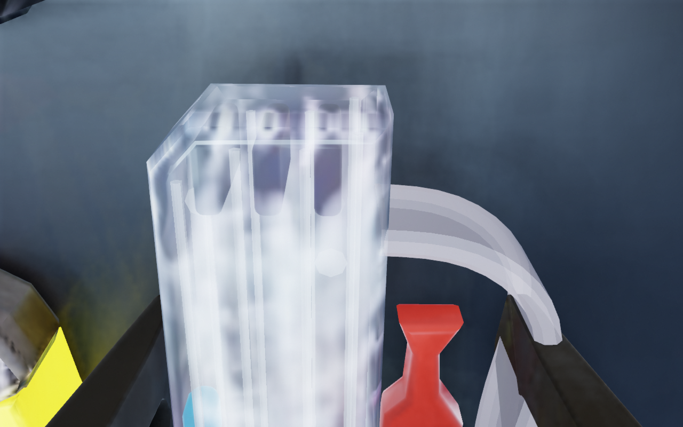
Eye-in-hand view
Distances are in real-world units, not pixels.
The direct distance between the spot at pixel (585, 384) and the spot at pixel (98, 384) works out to two inches.
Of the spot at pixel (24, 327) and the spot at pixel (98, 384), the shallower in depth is the spot at pixel (98, 384).
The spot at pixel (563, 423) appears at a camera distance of three inches.
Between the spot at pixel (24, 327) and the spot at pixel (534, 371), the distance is four inches.
